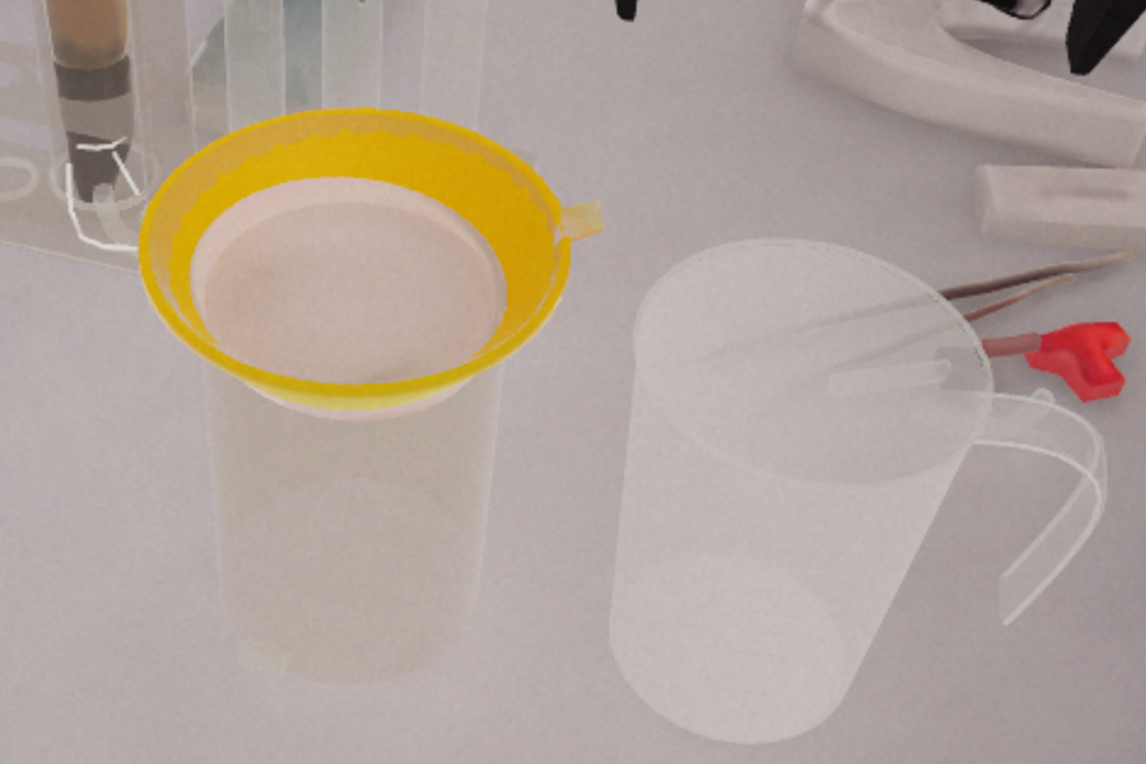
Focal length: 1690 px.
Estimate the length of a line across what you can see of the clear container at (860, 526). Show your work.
True size ≈ 12.7 cm
Edges: (847, 690), (882, 259)
Apparent size = sqrt((882 - 847)^2 + (690 - 259)^2) = 432 px
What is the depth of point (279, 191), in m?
0.480
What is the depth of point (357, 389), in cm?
40.7
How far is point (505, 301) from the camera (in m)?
0.456
